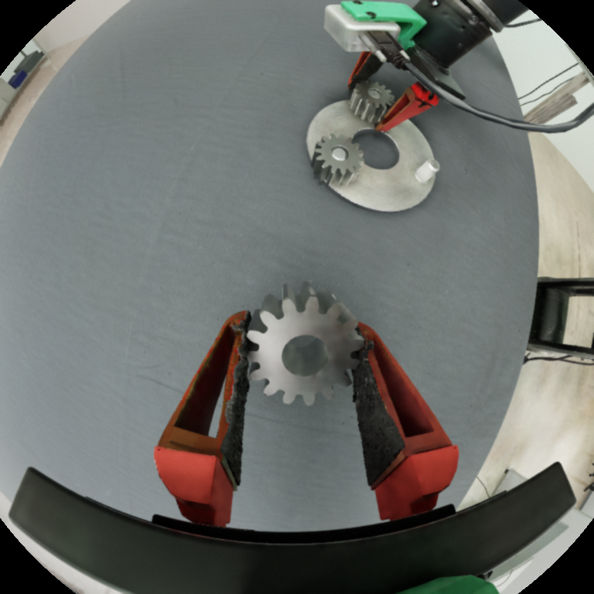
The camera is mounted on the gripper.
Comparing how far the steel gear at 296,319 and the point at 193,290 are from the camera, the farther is the point at 193,290.
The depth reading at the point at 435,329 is 9 in.
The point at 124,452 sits 8 in from the camera.
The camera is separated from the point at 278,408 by 8 in.
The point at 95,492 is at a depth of 8 in.
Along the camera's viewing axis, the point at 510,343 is 9 in out.
